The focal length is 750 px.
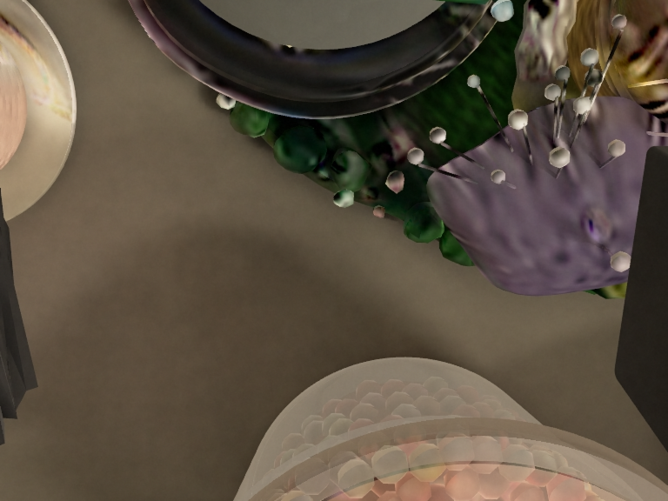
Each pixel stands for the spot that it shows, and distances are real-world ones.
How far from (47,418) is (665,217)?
0.17 meters

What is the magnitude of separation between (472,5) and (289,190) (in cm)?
6.5

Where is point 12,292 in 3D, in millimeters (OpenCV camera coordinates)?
(-34, 4, 79)

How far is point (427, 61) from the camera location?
156 mm

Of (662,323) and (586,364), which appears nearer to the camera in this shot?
(662,323)

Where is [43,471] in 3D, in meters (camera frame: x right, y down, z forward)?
(-0.078, 0.060, 0.202)

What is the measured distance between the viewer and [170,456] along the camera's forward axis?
0.662 feet

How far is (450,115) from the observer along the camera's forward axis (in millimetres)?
180

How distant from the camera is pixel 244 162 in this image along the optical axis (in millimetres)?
189

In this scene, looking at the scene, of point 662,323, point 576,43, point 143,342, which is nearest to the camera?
point 662,323

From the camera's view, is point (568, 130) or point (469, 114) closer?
point (568, 130)

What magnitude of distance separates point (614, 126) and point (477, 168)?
1.05 inches

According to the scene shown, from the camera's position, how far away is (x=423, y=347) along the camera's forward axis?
198 millimetres

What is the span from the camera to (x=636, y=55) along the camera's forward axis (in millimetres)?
139

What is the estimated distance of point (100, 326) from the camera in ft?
0.64

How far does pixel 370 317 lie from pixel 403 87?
2.51 inches

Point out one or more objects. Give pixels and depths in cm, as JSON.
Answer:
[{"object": "purple pincushion", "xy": [512, 192], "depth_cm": 14.5}]

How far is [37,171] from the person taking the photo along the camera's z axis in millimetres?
187
